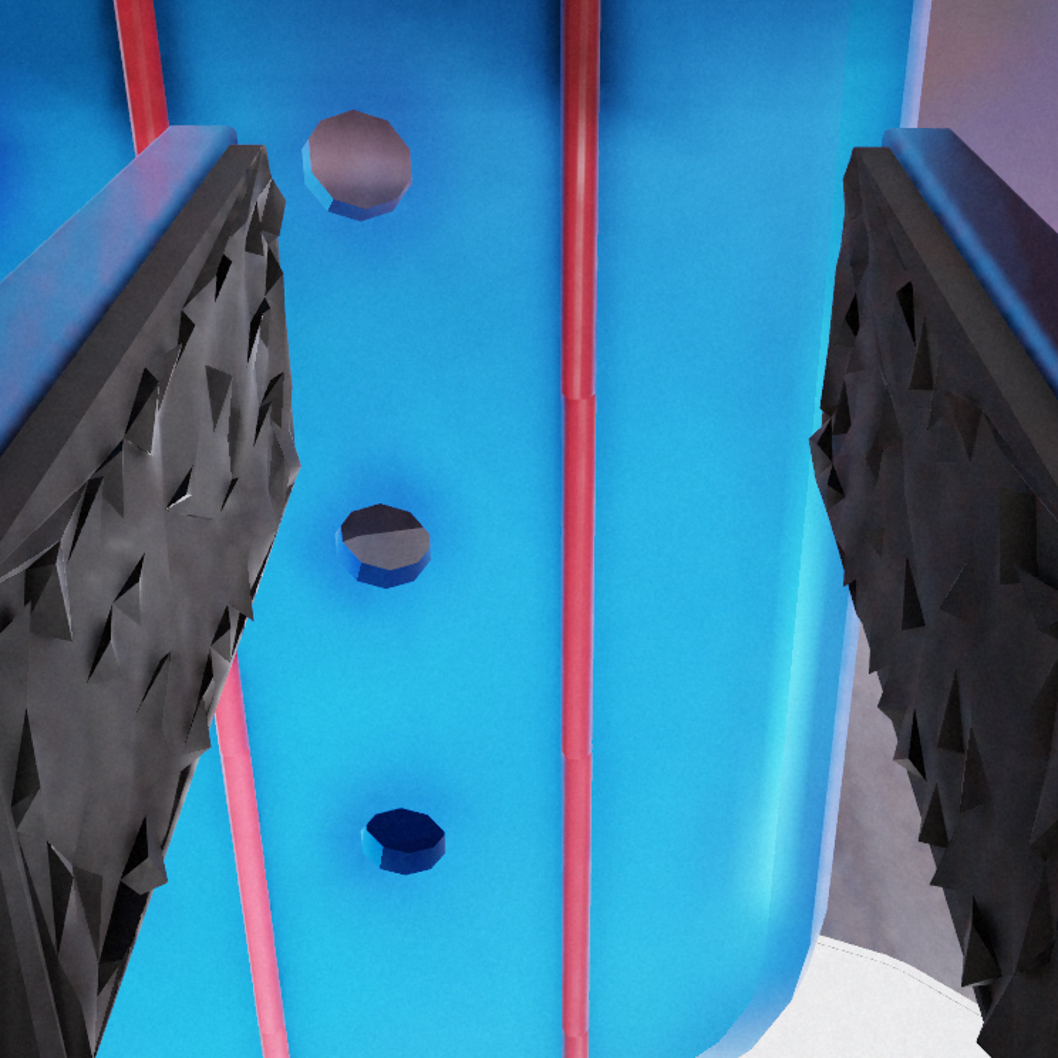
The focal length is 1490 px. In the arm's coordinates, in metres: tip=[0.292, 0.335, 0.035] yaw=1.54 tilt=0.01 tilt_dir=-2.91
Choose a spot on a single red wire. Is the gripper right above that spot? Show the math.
Single red wire: at (575, 892)
Spot straight below the gripper: (563, 116)
Offset right in the image ≈ 0.002 m
Offset up in the image ≈ -0.094 m
Image right, in the arm's axes = (cos(yaw), sin(yaw)) = (cos(1.54), sin(1.54)) = (0.031, 1.000)
Image up, in the arm's axes = (-sin(yaw), cos(yaw)) = (-1.000, 0.031)
Move = offset right × image right + offset up × image up = 0.002 × (0.031, 1.000) + (-0.094) × (-1.000, 0.031) = (0.094, -0.001) m
New position = tip + move = (0.292, 0.335) + (0.094, -0.001) = (0.386, 0.334) m
Length of the move = √(0.094² + (-0.001)²) = 0.094 m
Lined up (within 0.02 m)? 0.094 ≥ 0.02, so no
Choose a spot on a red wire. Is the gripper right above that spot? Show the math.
Red wire: at (259, 940)
Spot straight below the gripper: (563, 116)
Offset right in the image ≈ -0.038 m
Offset up in the image ≈ -0.102 m
Image right, in the arm's axes = (cos(yaw), sin(yaw)) = (cos(1.54), sin(1.54)) = (0.031, 1.000)
Image up, in the arm's axes = (-sin(yaw), cos(yaw)) = (-1.000, 0.031)
Move = offset right × image right + offset up × image up = -0.038 × (0.031, 1.000) + (-0.102) × (-1.000, 0.031) = (0.101, -0.041) m
New position = tip + move = (0.292, 0.335) + (0.101, -0.041) = (0.393, 0.294) m
Length of the move = √(0.101² + (-0.041)²) = 0.109 m
Lined up (within 0.02 m)? 0.109 ≥ 0.02, so no
